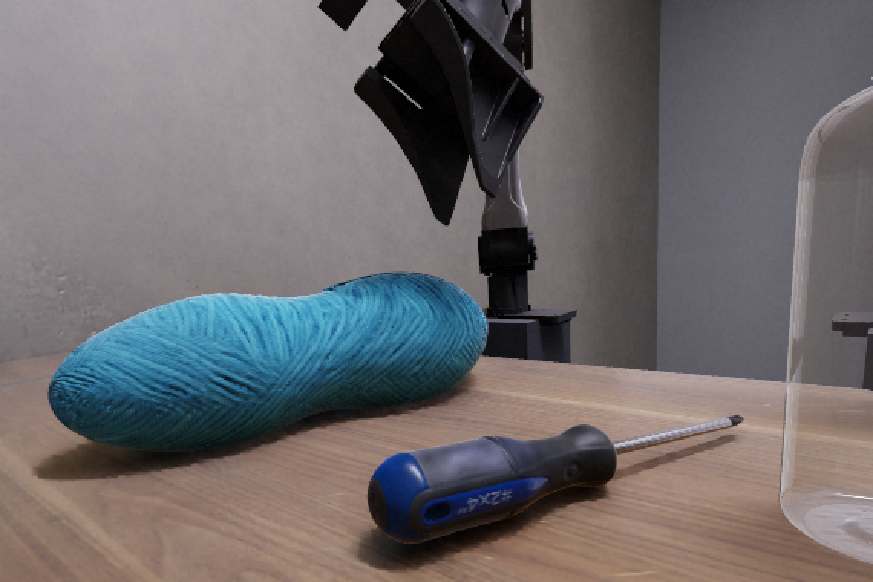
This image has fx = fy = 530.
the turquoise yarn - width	9 cm
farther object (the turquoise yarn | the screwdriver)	the turquoise yarn
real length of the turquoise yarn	29 cm
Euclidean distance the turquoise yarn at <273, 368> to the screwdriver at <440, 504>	16 cm
